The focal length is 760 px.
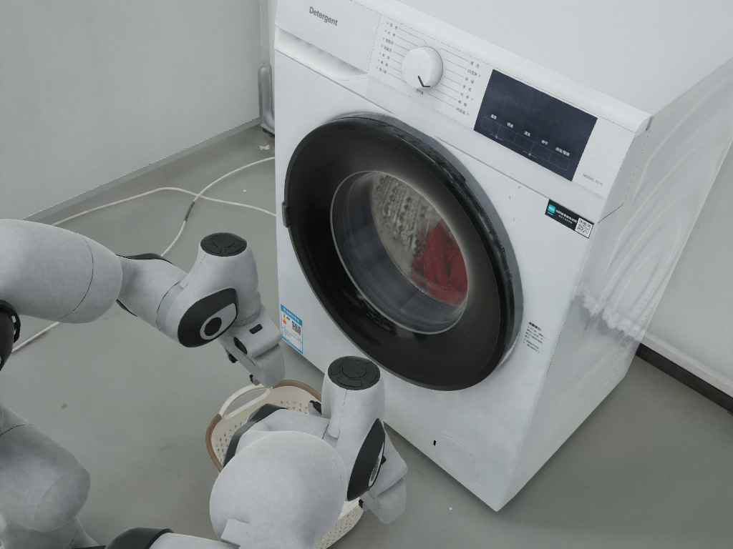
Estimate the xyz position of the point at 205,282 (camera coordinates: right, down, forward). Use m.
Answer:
(-0.235, 0.012, 1.113)

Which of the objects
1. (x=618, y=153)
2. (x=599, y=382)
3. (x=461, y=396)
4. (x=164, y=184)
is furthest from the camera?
(x=164, y=184)

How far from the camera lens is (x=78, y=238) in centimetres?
89.8

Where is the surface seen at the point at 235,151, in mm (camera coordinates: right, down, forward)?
(-388, -367, 2264)

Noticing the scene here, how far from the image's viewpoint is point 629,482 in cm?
150.7

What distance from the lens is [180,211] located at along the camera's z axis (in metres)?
2.044

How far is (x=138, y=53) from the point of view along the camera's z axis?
1.838 m

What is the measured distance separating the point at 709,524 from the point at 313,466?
109.4 centimetres

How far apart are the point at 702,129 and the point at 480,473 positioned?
696 mm

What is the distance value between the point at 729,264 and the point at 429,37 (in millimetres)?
844

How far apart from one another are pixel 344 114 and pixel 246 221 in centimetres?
90.8

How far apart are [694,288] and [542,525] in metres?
0.582

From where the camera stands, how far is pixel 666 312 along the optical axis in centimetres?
165.5

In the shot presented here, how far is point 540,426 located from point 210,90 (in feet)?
4.247

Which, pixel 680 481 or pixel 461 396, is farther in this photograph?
pixel 680 481

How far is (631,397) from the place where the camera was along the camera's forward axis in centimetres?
166.7

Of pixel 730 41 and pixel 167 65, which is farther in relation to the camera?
pixel 167 65

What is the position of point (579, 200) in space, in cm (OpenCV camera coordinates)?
(26.4, -9.2, 94.3)

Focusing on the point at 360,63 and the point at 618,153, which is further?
the point at 360,63

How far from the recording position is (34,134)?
1752mm

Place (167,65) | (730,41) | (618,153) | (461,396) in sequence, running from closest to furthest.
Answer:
(618,153) → (730,41) → (461,396) → (167,65)

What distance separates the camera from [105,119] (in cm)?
186.9

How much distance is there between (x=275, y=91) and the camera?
1.265m
